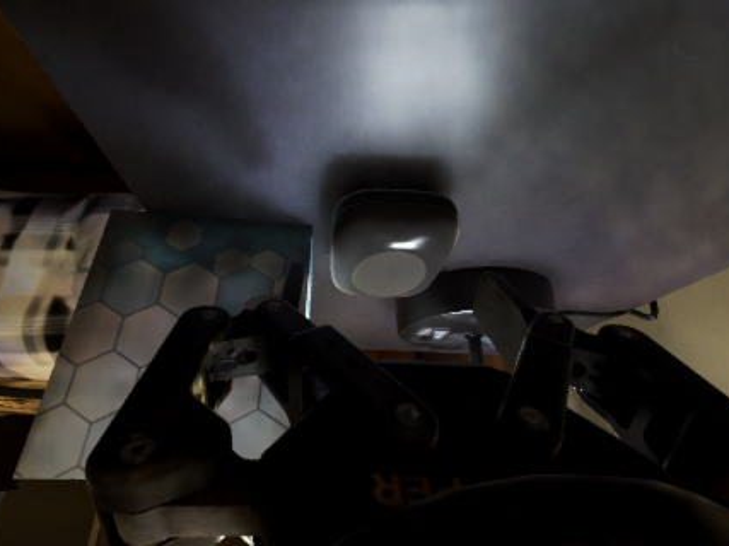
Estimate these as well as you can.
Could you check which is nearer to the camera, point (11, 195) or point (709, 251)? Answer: Point (709, 251).
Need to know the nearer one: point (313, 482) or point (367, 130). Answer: Point (313, 482).
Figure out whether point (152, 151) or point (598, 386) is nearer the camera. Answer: Point (598, 386).
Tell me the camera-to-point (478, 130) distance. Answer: 146 millimeters.
